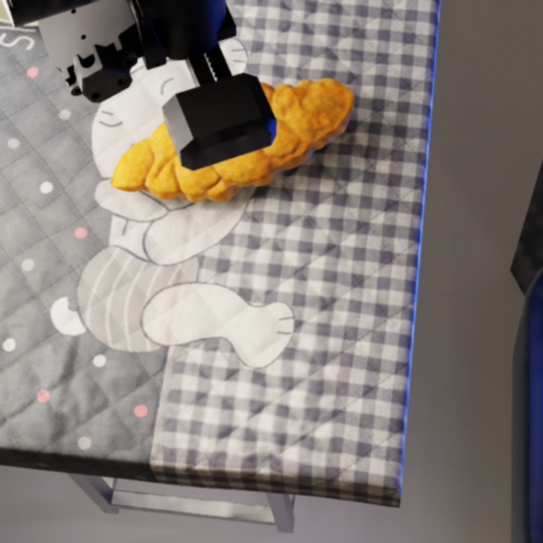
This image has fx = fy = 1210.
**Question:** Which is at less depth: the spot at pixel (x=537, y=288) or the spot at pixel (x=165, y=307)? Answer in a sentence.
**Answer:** The spot at pixel (x=165, y=307) is closer.

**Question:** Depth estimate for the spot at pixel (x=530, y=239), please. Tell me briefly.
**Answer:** 1.53 m or so.

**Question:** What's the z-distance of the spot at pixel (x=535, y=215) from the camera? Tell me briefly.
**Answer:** Roughly 1.48 m from the viewpoint.

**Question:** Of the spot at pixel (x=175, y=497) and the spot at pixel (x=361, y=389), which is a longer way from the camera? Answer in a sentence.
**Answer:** I'd go with the spot at pixel (x=175, y=497).

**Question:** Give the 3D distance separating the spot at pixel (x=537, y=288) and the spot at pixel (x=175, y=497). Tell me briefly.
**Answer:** approx 0.52 m

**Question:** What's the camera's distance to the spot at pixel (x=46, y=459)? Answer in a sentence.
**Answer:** The camera is 0.85 m from the spot at pixel (x=46, y=459).

